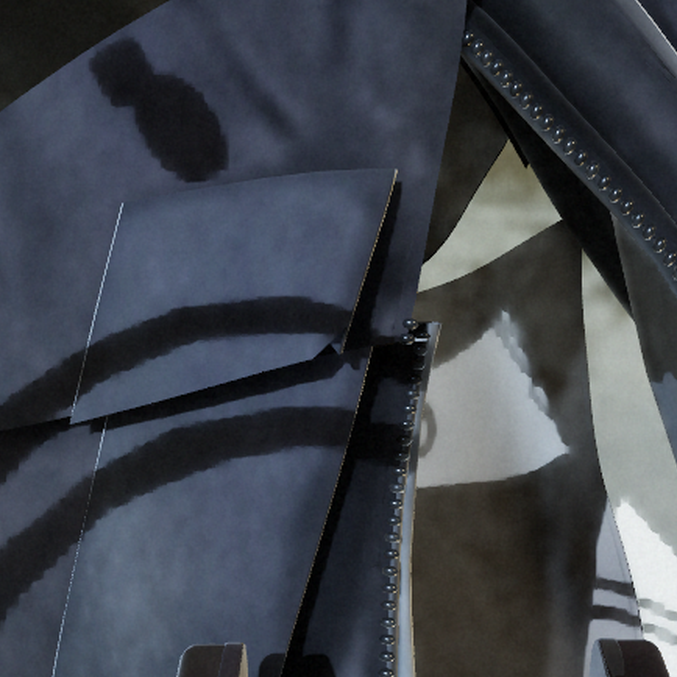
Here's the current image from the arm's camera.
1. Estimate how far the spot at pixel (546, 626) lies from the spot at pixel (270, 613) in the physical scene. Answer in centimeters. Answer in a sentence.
The distance of the spot at pixel (270, 613) from the spot at pixel (546, 626) is about 28.6 cm.
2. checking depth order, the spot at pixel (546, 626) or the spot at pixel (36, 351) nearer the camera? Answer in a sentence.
Weighing the spot at pixel (546, 626) against the spot at pixel (36, 351) for camera distance, the nearer is the spot at pixel (36, 351).
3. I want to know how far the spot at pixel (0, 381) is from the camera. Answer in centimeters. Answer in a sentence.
From the look of it, the spot at pixel (0, 381) is 14.1 cm from the camera.
